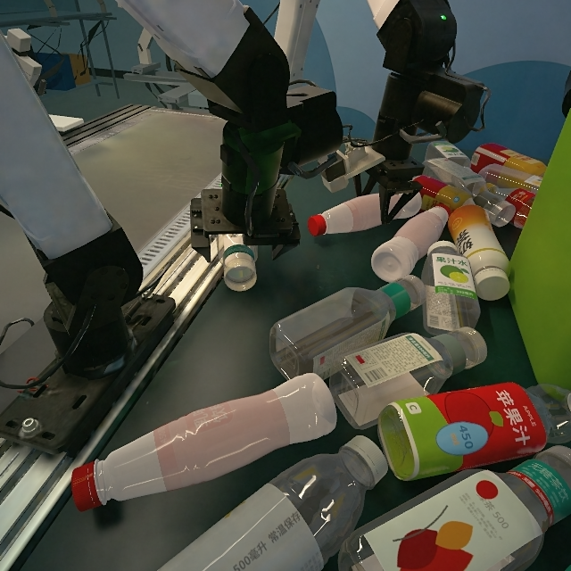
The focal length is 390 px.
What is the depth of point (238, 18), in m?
0.29
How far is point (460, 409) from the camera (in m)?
0.31
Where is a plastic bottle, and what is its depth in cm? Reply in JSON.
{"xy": [453, 439], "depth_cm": 30.0}
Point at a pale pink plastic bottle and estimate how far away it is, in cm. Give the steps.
Position in the image: (167, 447)
Edges: (95, 487), (331, 394)
Size in pixels = √((331 - 95)² + (487 - 394)²) = 254 px
Real size ≈ 19.0 cm
Distance = focal length × real size / size in pixels = 390 × 19.0 / 254 = 29.2 cm
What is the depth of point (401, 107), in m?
0.53
